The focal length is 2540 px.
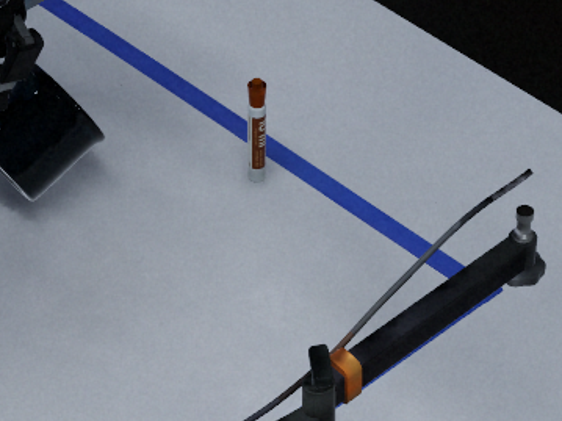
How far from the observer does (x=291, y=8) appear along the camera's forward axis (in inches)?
105.38

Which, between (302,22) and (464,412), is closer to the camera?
(464,412)

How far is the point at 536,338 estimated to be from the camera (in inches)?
90.94

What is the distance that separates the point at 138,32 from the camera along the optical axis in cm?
264.4

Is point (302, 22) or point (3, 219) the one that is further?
point (302, 22)

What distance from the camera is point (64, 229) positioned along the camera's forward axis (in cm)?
241.4

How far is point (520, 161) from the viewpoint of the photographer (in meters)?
2.495

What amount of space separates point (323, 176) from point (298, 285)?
158mm

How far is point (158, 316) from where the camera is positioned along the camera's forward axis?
2.327 m

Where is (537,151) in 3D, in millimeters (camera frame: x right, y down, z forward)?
(254, -59, 2507)

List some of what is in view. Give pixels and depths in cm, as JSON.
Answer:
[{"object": "black mug", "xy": [44, 149], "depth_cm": 235.2}, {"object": "marker", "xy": [259, 113], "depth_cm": 240.9}]

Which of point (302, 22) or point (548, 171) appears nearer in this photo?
point (548, 171)

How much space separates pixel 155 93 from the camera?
2.569 meters

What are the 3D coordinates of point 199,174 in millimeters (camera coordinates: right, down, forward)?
(-79, -35, 2476)

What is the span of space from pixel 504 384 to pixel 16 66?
520 mm

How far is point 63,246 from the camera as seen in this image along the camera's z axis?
7.862 feet

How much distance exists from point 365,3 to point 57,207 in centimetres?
44.7

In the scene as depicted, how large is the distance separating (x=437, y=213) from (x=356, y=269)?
11.3 cm
